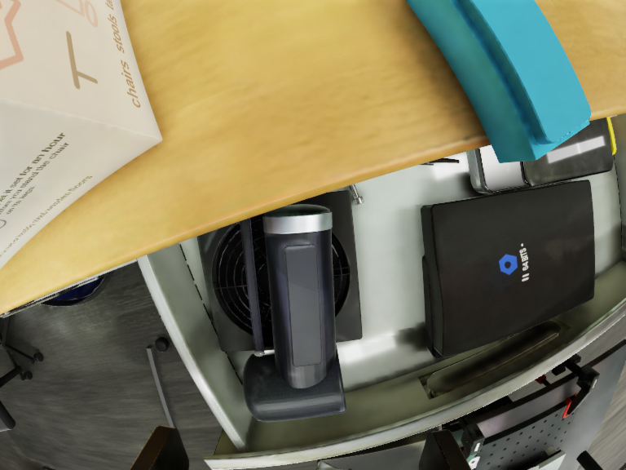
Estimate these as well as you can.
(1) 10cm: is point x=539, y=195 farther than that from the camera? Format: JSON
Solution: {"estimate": true}
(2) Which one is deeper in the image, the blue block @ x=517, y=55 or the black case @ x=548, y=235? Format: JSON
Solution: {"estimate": "black case"}
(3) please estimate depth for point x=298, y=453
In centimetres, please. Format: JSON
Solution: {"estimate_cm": 19.4}
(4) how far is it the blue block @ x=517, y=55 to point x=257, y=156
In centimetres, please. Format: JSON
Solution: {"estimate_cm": 7.8}
